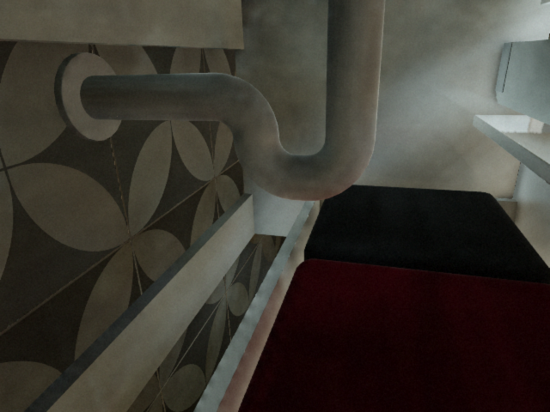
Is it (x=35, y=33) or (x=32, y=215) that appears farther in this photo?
(x=32, y=215)

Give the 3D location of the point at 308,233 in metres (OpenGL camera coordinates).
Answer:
(0.054, -0.043, -0.586)

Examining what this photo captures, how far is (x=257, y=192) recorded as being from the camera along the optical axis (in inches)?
28.96

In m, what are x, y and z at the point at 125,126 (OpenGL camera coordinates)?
(-0.156, 0.083, -0.382)

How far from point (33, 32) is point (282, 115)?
1.478ft

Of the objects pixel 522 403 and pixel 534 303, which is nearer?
pixel 522 403

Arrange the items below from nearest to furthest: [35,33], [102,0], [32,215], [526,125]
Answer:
[35,33] < [32,215] < [102,0] < [526,125]

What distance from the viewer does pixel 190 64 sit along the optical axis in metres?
0.501

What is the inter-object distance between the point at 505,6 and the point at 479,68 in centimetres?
8.5

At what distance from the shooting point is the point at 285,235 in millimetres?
755

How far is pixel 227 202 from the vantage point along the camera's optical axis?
2.175 ft

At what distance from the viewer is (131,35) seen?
0.353 meters

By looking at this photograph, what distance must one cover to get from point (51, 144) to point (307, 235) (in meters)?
0.372

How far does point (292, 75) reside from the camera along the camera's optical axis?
2.078 ft

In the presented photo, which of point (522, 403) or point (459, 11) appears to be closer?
point (522, 403)

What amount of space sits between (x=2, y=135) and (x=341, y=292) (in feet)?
0.970

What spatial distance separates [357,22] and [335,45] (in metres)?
0.020

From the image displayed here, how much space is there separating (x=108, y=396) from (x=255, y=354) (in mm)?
154

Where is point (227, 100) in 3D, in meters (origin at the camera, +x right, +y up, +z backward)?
(-0.036, 0.080, -0.278)

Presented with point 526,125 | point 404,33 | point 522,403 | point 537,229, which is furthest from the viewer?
point 404,33

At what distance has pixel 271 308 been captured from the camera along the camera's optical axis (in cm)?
38.4

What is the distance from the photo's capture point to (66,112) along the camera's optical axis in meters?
0.299

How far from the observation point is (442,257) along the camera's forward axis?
1.287 feet
